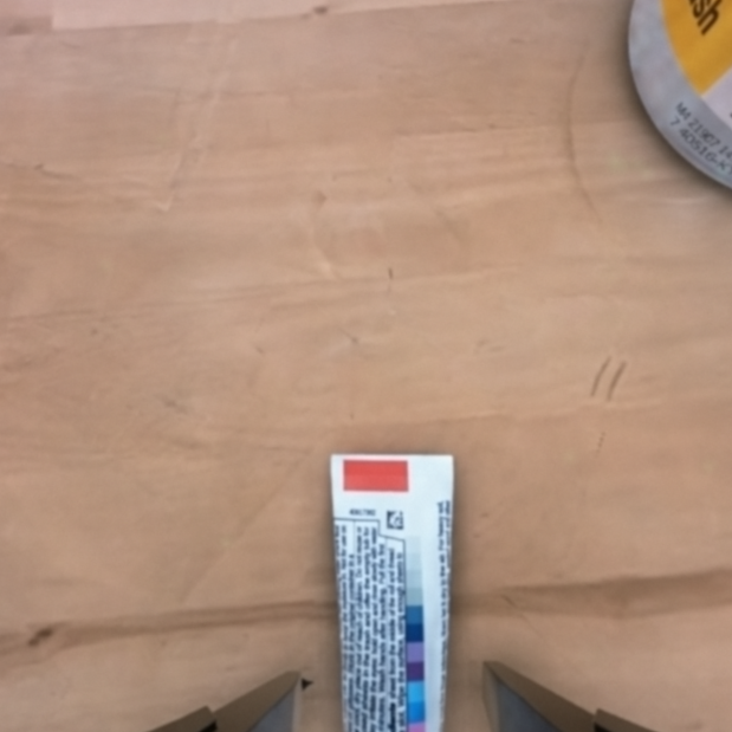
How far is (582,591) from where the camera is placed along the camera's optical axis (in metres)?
0.115

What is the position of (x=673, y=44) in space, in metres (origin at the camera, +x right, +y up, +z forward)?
(0.086, 0.089, 0.113)

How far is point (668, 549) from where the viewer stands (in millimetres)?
116

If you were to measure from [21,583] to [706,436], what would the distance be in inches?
8.03

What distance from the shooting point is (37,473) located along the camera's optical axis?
0.119m

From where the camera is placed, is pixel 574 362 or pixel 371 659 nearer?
pixel 371 659

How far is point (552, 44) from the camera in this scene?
0.136m

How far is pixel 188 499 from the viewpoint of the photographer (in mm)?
118

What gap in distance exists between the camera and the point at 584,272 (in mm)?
126

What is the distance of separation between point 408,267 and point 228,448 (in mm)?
78

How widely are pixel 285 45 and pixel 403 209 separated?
0.230 feet

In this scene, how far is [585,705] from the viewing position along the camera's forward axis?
0.111 m

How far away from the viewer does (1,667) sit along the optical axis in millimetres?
113

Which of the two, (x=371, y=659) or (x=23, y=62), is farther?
(x=23, y=62)

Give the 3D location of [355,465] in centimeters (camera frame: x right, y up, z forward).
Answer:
(-0.3, -2.8, 11.5)

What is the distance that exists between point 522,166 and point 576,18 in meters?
0.057
